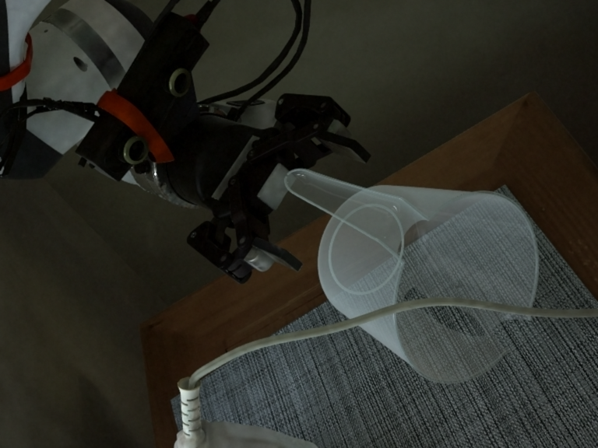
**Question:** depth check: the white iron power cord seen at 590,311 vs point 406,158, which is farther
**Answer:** Probably point 406,158.

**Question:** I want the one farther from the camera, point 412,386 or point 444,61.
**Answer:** Point 444,61 is further.

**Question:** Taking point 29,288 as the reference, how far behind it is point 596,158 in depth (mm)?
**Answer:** Point 596,158 is 338 mm farther back.

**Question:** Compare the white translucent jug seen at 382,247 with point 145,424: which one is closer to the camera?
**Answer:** The white translucent jug seen at 382,247 is nearer the lens.

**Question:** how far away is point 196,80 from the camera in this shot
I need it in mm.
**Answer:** Roughly 1127 mm.

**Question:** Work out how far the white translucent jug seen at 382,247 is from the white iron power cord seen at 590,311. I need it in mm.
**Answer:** I'd say 139 mm.

